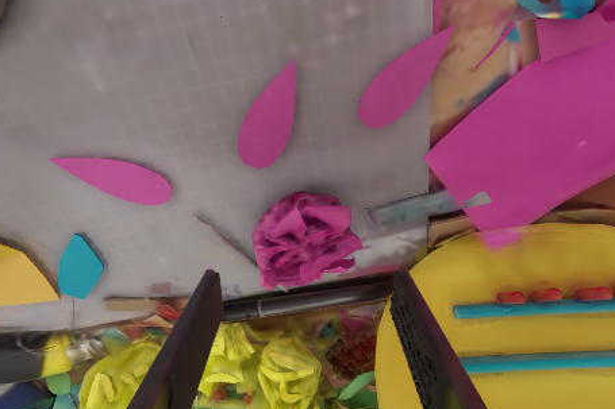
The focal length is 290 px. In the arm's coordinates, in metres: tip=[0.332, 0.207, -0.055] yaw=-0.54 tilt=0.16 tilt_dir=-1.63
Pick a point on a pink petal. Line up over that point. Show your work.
Pink petal: pixel (271, 138)
Going straight down, the gripper lands at: (305, 272)
Offset right in the image ≈ -0.015 m
Offset up in the image ≈ 0.058 m
Image right, in the arm's axes = (cos(yaw), sin(yaw)) = (cos(-0.54), sin(-0.54)) = (0.858, -0.514)
Image up, in the arm's axes = (-sin(yaw), cos(yaw)) = (0.514, 0.858)
Move = offset right × image right + offset up × image up = -0.015 × (0.858, -0.514) + 0.058 × (0.514, 0.858) = (0.017, 0.057) m
Target = tip + move = (0.332, 0.207) + (0.017, 0.057) = (0.349, 0.264) m
Distance to move = √(0.017² + 0.057²) = 0.059 m
Already lined up (within 0.02 m)? 0.059 ≥ 0.02, so no
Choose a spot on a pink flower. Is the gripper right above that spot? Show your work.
Pink flower: pixel (300, 259)
Going straight down, the gripper lands at: (305, 272)
Offset right in the image ≈ -0.002 m
Offset up in the image ≈ -0.007 m (measured parallel to the ground, though from here the point appears above the landing spot)
Image right, in the arm's axes = (cos(yaw), sin(yaw)) = (cos(-0.54), sin(-0.54)) = (0.858, -0.514)
Image up, in the arm's axes = (-sin(yaw), cos(yaw)) = (0.514, 0.858)
Move = offset right × image right + offset up × image up = -0.002 × (0.858, -0.514) + (-0.007) × (0.514, 0.858) = (-0.005, -0.005) m
Target = tip + move = (0.332, 0.207) + (-0.005, -0.005) = (0.327, 0.202) m
Distance to move = √((-0.005)² + (-0.005)²) = 0.007 m
Lined up (within 0.02 m)? 0.007 < 0.02, so yes
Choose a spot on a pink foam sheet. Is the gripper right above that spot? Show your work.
Pink foam sheet: pixel (587, 141)
Going straight down, the gripper lands at: (305, 272)
Offset right in the image ≈ 0.169 m
Offset up in the image ≈ 0.054 m
Image right, in the arm's axes = (cos(yaw), sin(yaw)) = (cos(-0.54), sin(-0.54)) = (0.858, -0.514)
Image up, in the arm's axes = (-sin(yaw), cos(yaw)) = (0.514, 0.858)
Move = offset right × image right + offset up × image up = 0.169 × (0.858, -0.514) + 0.054 × (0.514, 0.858) = (0.173, -0.041) m
Target = tip + move = (0.332, 0.207) + (0.173, -0.041) = (0.505, 0.166) m
Distance to move = √(0.173² + (-0.041)²) = 0.178 m
Lined up (within 0.02 m)? 0.178 ≥ 0.02, so no
